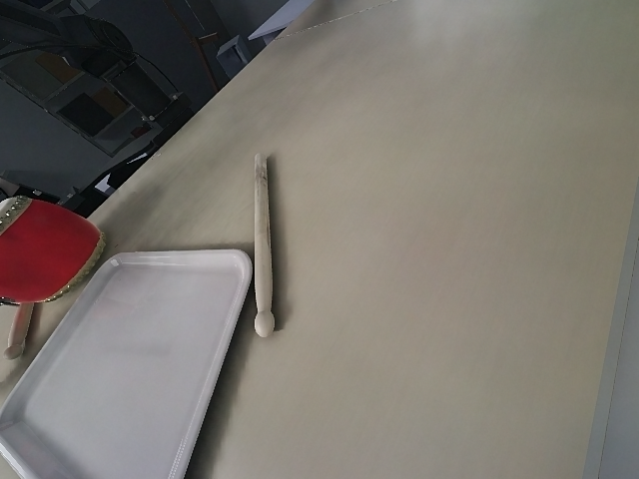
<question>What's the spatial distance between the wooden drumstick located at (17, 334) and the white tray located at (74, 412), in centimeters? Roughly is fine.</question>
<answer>21 cm</answer>
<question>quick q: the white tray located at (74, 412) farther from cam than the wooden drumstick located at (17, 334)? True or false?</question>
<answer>false</answer>
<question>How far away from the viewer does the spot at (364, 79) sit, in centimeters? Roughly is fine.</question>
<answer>30 cm</answer>
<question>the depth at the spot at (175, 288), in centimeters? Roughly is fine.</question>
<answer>23 cm</answer>
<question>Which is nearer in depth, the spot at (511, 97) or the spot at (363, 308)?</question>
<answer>the spot at (363, 308)</answer>
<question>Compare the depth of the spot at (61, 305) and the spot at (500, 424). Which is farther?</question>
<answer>the spot at (61, 305)</answer>
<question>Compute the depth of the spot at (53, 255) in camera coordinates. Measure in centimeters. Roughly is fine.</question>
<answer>28 cm</answer>
